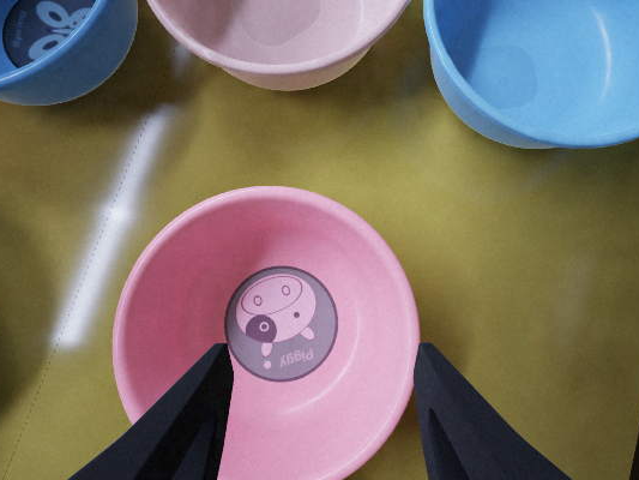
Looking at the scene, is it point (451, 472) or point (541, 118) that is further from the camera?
point (541, 118)

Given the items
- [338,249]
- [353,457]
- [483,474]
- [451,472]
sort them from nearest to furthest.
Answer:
[483,474] < [451,472] < [353,457] < [338,249]

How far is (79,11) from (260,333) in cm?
56.3

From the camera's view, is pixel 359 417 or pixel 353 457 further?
pixel 359 417

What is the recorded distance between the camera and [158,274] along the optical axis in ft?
1.316

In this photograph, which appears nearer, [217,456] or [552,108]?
[217,456]

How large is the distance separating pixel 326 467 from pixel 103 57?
57.1cm

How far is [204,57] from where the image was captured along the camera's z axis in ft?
1.325

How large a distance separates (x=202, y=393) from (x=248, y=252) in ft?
1.406

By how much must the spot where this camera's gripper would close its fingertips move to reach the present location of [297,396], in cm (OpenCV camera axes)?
(-3.0, 17.9, 37.9)

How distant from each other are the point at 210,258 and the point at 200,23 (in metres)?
0.351

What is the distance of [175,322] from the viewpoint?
45.3 cm

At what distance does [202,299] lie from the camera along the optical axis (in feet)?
1.592

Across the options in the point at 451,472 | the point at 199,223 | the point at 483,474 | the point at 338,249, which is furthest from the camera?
the point at 338,249

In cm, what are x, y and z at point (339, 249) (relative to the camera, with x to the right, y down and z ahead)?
(2.7, 1.2, 46.8)

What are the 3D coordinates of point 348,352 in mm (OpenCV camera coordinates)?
(39, 153, 477)

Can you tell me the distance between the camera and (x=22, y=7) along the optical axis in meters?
0.552

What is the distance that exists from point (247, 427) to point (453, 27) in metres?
0.636

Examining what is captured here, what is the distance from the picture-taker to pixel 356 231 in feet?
1.248

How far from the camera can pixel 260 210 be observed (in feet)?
1.363

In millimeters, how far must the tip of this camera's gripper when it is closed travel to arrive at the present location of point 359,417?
350

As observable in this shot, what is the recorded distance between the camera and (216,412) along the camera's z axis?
3.22 inches

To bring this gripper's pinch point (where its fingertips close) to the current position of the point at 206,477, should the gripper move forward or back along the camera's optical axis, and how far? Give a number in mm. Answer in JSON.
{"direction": "back", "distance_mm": 17}

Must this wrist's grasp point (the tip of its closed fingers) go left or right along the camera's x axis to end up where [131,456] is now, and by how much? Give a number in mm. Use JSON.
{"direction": "left", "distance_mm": 30}

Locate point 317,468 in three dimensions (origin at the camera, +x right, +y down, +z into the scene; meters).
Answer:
(-0.002, 0.236, 0.361)

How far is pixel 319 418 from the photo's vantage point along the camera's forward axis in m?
0.445

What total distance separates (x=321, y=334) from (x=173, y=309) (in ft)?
0.642
